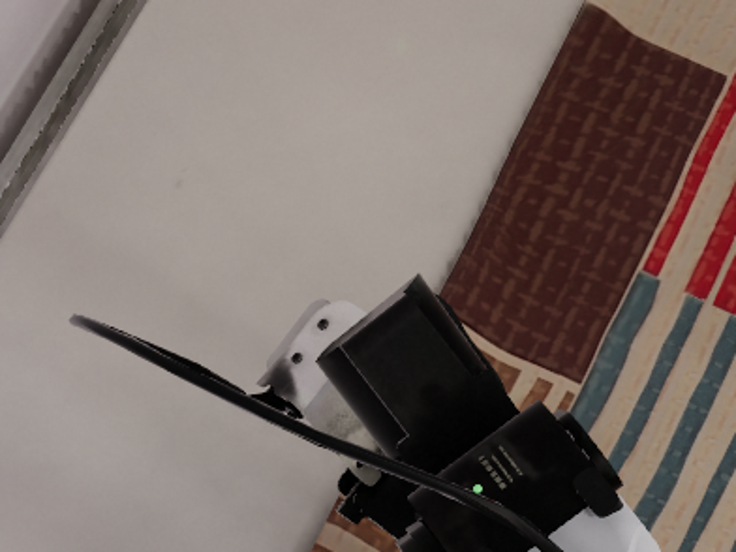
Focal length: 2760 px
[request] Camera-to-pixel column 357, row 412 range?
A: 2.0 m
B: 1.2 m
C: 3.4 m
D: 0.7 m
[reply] B
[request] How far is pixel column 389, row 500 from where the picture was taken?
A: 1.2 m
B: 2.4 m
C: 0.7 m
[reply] A
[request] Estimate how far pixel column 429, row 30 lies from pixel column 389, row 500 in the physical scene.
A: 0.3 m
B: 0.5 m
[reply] A
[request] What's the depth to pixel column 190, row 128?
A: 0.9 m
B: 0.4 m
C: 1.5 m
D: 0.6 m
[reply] C
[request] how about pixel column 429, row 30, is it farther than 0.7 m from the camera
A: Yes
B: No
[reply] A
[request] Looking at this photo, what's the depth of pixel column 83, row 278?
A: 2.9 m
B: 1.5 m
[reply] B
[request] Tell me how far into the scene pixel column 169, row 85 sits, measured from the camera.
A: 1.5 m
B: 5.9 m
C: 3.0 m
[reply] A
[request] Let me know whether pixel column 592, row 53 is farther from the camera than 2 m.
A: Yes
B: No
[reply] B
